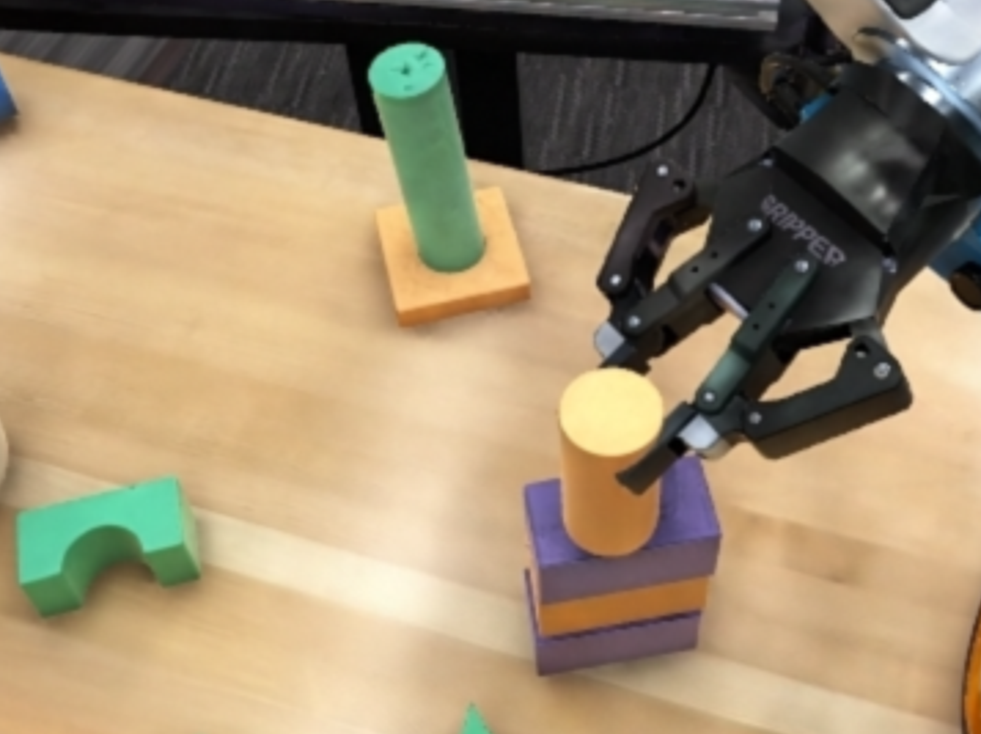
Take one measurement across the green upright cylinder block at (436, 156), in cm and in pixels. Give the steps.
Physical span ≈ 3.7 cm
Endpoints: (393, 166), (463, 150)
Span in the image = √((463 - 393)² + (166 - 150)²) = 72 px
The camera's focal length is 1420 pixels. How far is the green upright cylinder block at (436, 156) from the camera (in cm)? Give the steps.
Distance from the camera = focal length × physical span / span in the image = 1420 × 3.7 / 72 = 73.0 cm
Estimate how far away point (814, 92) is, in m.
0.960
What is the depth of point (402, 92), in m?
0.683
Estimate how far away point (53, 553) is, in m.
0.656
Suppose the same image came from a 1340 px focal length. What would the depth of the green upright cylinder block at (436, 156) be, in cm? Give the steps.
Distance from the camera = focal length × physical span / span in the image = 1340 × 3.7 / 72 = 68.9 cm
